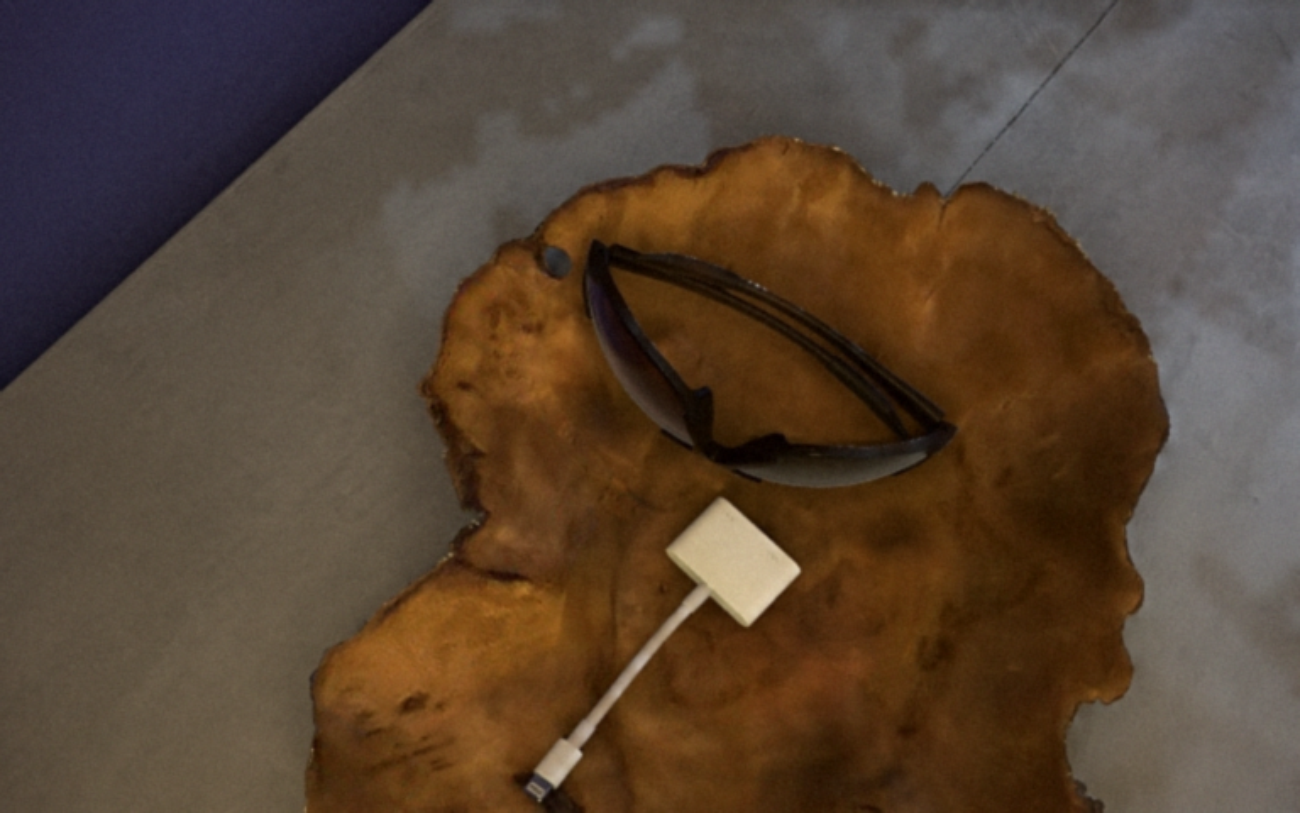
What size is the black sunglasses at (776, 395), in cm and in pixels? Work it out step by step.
True size ≈ 12.2 cm
Endpoints: (582, 294), (913, 467)
Size in pixels = sqrt((913 - 582)^2 + (467 - 294)^2) = 373 px
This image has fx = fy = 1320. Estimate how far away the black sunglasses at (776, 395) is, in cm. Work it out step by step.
Distance from the camera = focal length * true size / size in pixels = 1320 * 12.2 / 373 = 43.2 cm
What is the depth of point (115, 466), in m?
0.475
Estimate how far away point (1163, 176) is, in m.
0.507
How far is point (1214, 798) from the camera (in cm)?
41.6
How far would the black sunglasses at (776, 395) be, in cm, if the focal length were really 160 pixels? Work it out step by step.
Distance from the camera = focal length * true size / size in pixels = 160 * 12.2 / 373 = 5.2 cm
